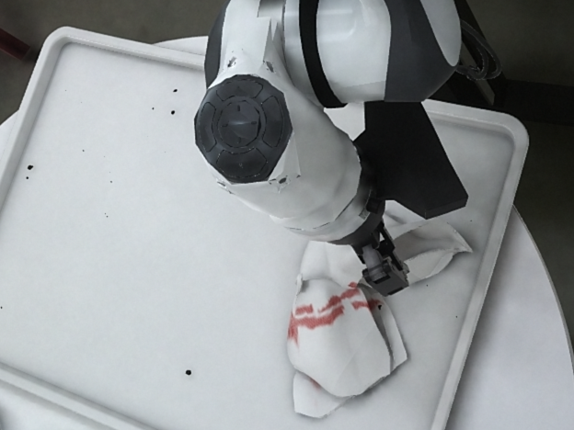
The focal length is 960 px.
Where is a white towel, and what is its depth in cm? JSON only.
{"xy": [339, 367], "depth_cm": 97.2}
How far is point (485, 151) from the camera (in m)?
1.014
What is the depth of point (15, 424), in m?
1.157
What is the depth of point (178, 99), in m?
1.188
